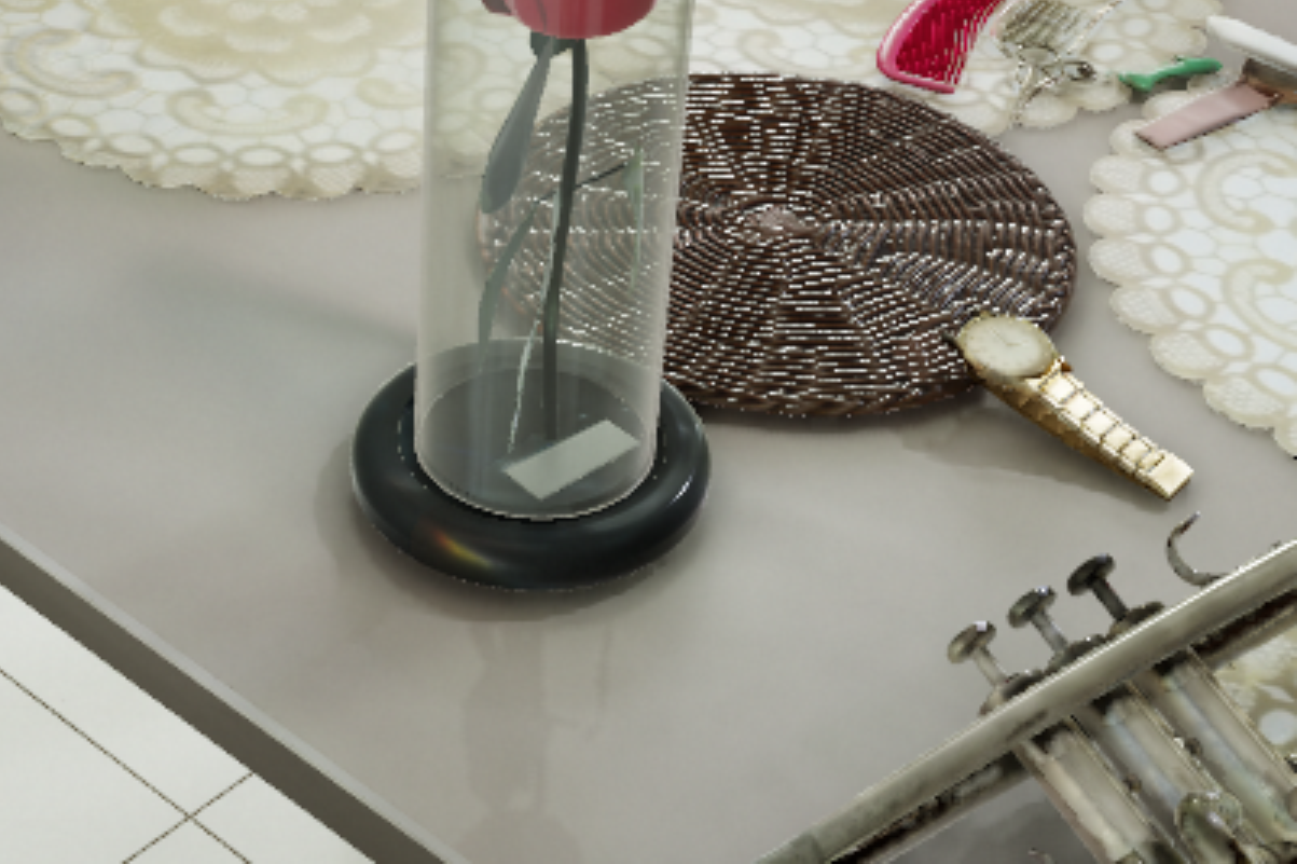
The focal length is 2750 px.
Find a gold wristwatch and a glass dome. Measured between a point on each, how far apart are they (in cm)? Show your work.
Gold wristwatch: at (994, 338), depth: about 105.9 cm
Glass dome: at (528, 564), depth: about 96.4 cm
Offset in the image plane: about 19.6 cm
Depth offset = 105.9 - 96.4 = 9.5 cm
Total distance = sqrt(offset in the image plane^2 + depth offset^2) = sqrt(19.6^2 + 9.5^2) = 21.8 cm
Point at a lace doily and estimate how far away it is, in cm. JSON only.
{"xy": [205, 43], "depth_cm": 127.8}
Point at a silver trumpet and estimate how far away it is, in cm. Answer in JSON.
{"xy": [1117, 674], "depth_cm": 84.6}
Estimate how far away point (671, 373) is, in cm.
107.0
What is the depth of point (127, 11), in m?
1.30
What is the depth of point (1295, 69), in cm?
125.6
